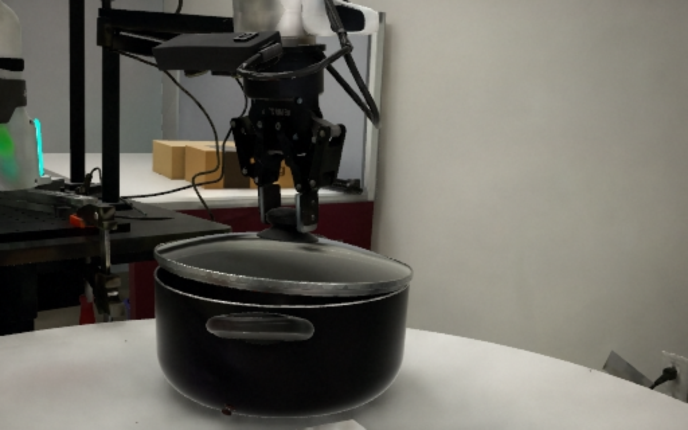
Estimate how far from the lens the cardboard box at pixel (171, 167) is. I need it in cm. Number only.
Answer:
257
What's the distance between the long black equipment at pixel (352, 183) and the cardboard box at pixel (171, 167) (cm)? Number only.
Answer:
61
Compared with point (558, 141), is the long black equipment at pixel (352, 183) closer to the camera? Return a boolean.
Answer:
false
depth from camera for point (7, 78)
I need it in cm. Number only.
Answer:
101
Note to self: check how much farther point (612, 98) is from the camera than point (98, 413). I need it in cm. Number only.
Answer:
107
